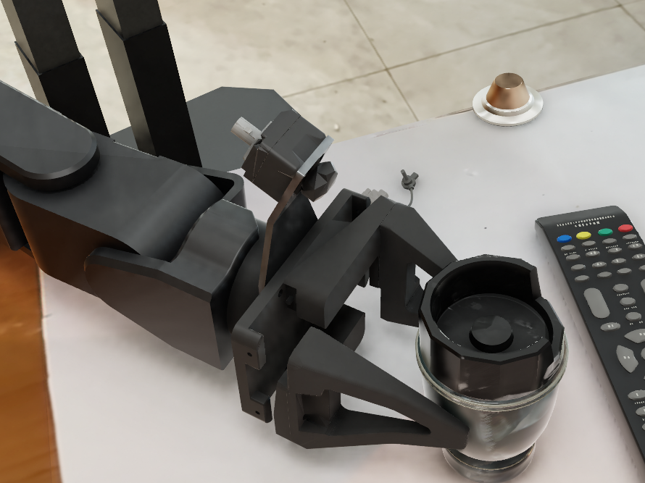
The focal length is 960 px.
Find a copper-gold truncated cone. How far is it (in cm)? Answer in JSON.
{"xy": [509, 111], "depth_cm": 61.5}
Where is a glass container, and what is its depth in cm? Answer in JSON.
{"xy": [518, 367], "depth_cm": 36.4}
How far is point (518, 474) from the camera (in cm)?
43.6
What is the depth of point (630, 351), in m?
0.46
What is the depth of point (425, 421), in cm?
39.6
